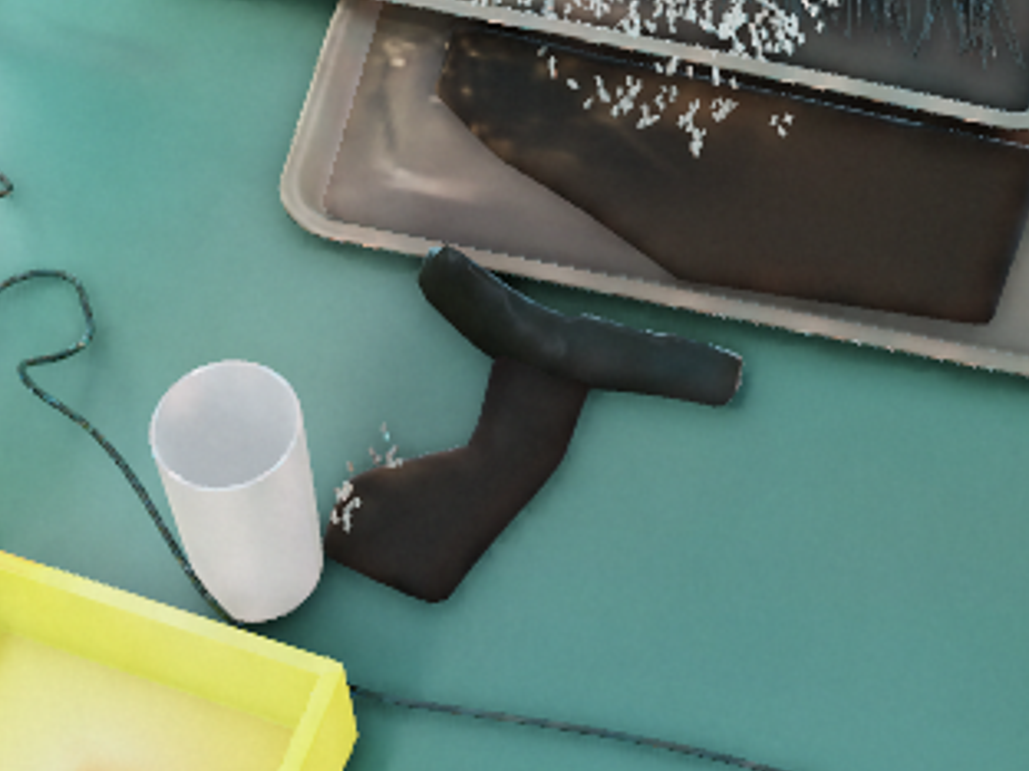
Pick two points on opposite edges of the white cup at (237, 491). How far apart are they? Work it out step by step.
Real size ≈ 7.4 cm
Opposite edges: (168, 503), (313, 479)
Size in the image = √((313 - 168)² + (503 - 479)²) = 147 px
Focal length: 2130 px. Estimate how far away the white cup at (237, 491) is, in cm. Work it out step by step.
Distance from the camera = focal length × real size / size in the image = 2130 × 7.4 / 147 = 107.2 cm
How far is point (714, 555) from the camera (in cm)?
118.4
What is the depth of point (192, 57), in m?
1.31
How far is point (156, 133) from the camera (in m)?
1.29
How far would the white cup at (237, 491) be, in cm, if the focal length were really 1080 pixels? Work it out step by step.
Distance from the camera = focal length × real size / size in the image = 1080 × 7.4 / 147 = 54.4 cm
